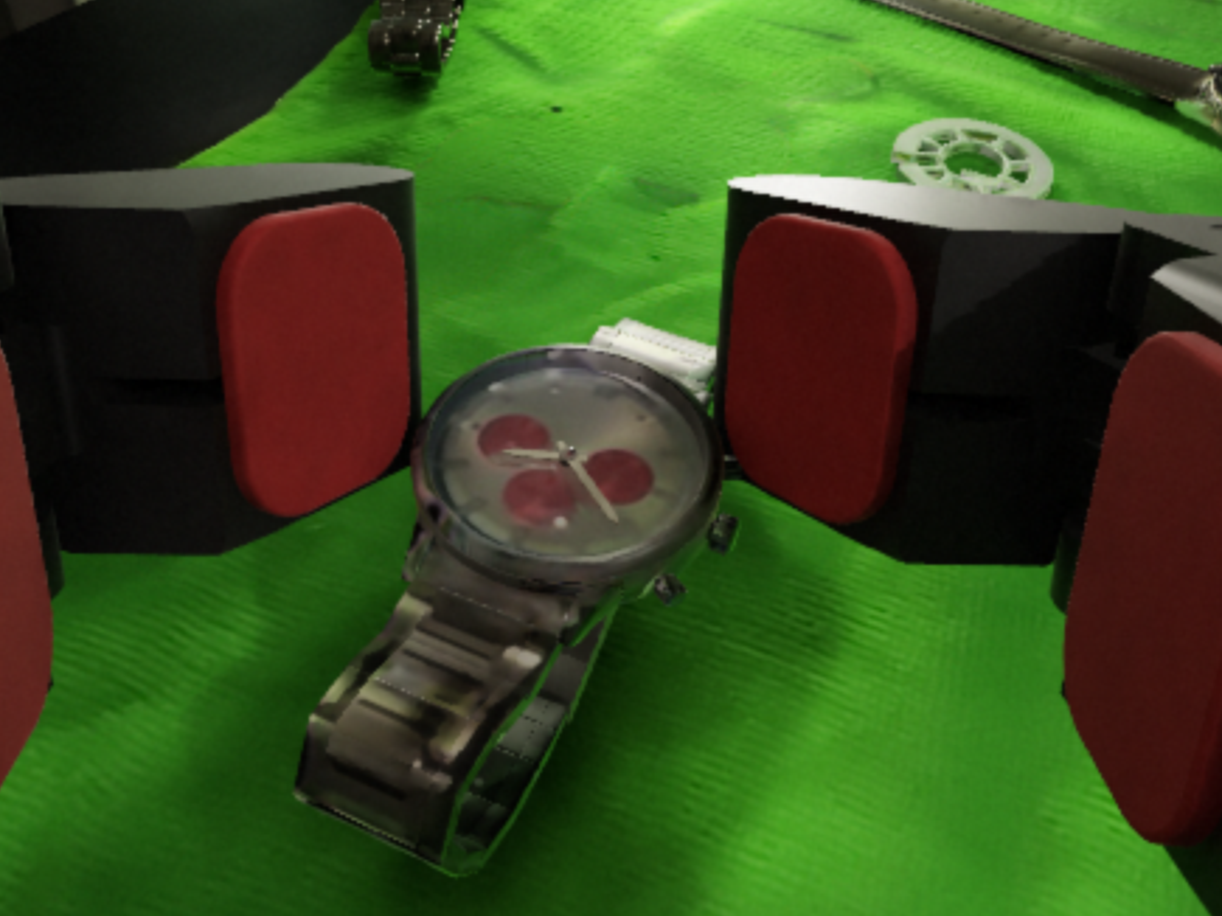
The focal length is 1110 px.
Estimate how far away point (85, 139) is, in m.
0.268
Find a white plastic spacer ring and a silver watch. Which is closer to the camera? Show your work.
White plastic spacer ring: at (984, 141), depth ≈ 27.0 cm
Silver watch: at (613, 450), depth ≈ 14.9 cm
Depths: 14.9 < 27.0
Closer to the camera: silver watch
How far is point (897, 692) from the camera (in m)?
0.171
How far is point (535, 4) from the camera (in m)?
0.318
